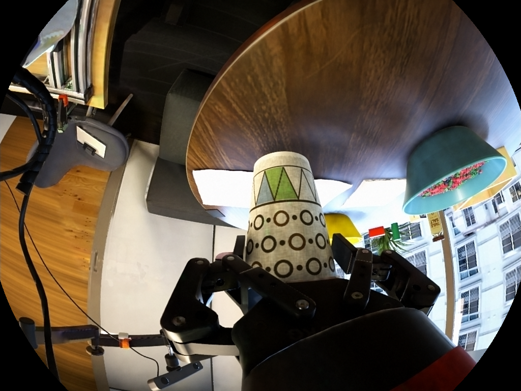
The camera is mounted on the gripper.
The white napkin located at (368, 194) within 35 centimeters of the fingers' ends? Yes or no?
Answer: yes
The white paper towel located at (232, 190) within 30 centimeters of the fingers' ends? Yes or no?
Answer: yes
